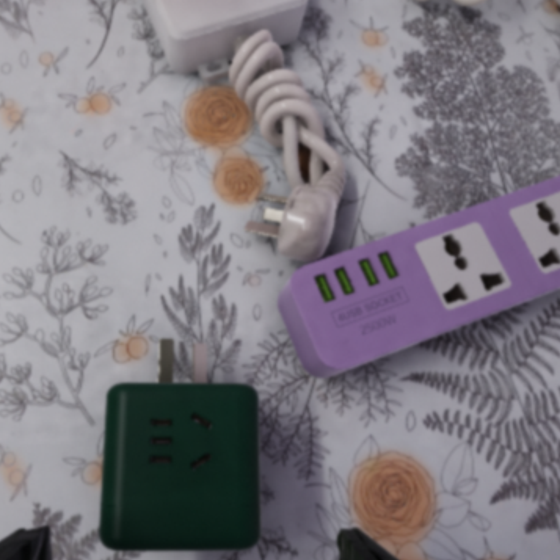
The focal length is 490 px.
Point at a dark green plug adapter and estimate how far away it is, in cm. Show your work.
Location: (204, 463)
Opposite edges: (180, 382), (180, 550)
Span in pixels = 550 - 382 = 168 px
Actual span ≈ 5.6 cm
Depth = focal length * actual span / span in pixels = 490 * 5.6 / 168 = 16.3 cm
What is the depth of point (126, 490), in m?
0.168
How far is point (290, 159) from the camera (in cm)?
24.5
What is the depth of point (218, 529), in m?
0.166
